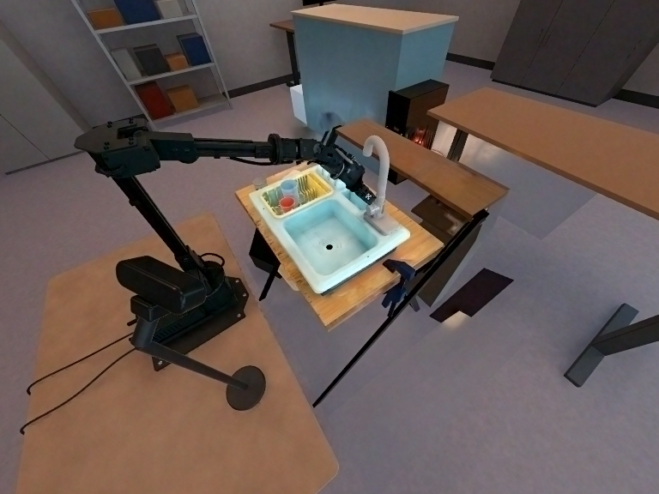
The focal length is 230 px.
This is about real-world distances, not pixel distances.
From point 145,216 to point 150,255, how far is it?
424mm

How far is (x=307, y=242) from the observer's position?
620 millimetres

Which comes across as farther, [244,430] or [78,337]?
[78,337]

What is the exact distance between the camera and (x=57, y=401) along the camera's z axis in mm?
463

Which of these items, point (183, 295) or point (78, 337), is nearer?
point (183, 295)

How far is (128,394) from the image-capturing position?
18.21 inches

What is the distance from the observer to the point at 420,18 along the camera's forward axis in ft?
4.753

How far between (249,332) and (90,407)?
1.049ft

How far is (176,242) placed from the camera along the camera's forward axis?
16.12 inches

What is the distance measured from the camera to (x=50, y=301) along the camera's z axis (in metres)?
0.610

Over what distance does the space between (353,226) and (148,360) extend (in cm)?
56.0

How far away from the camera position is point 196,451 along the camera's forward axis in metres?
0.402

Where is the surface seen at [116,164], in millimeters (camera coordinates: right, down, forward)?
(-241, -94, 261)

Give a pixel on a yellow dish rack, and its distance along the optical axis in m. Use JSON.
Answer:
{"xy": [312, 181], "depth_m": 0.686}

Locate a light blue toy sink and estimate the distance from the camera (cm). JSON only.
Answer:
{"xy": [307, 237], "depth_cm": 63.1}

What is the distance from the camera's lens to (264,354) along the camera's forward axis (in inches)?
19.45

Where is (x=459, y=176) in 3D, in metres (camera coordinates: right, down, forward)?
(0.378, -0.206, 0.669)

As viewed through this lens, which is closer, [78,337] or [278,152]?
[278,152]

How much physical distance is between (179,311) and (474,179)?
29.51 inches
